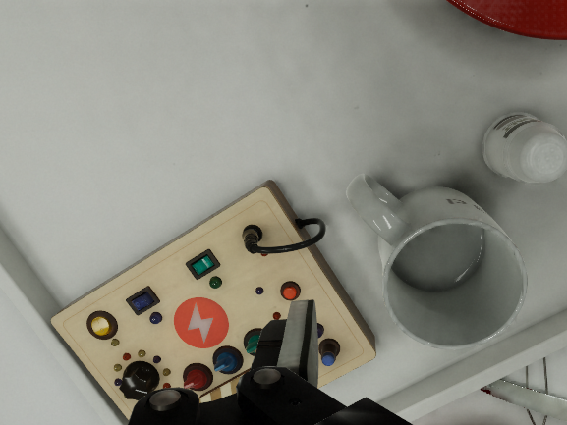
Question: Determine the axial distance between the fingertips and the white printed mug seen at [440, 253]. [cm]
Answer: Roughly 23.2 centimeters.

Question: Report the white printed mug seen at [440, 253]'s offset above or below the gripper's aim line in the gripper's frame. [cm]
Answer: Shift 6.7 centimeters down.

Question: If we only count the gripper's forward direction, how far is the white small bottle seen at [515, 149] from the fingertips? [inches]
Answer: 7.1 inches along the approach axis.

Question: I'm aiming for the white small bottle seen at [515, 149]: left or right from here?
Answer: Right, as far as I can tell.

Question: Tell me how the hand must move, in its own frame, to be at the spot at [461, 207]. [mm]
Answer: It's 38 millimeters right, 16 millimeters down and 172 millimeters forward.

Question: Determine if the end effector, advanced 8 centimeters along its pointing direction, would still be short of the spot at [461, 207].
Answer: yep

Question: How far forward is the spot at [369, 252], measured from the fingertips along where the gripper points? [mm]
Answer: 240 millimeters along the approach axis.

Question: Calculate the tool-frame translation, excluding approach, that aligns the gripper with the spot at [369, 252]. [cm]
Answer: To center the spot at [369, 252] on the tool axis, the gripper moves 1.1 centimeters left and 7.0 centimeters down.

